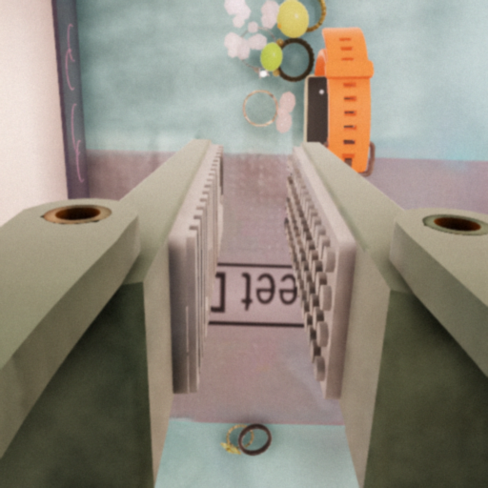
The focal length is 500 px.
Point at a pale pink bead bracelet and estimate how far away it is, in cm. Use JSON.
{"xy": [238, 47], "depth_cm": 24.0}
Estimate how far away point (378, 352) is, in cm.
4.6
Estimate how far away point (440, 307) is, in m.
0.037
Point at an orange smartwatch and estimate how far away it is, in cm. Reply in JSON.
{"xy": [334, 89], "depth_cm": 20.0}
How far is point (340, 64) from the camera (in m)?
0.201
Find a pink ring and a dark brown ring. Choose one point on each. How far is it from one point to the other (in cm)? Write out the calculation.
Pink ring: at (282, 118), depth ≈ 25.5 cm
Dark brown ring: at (253, 452), depth ≈ 33.0 cm
Difference across the image ≈ 20.1 cm
Depth difference = 33.0 − 25.5 = 7.5 cm
Straight-line distance = √(difference across the image² + depth difference²) = √(20.1² + 7.5²) = 21.5 cm
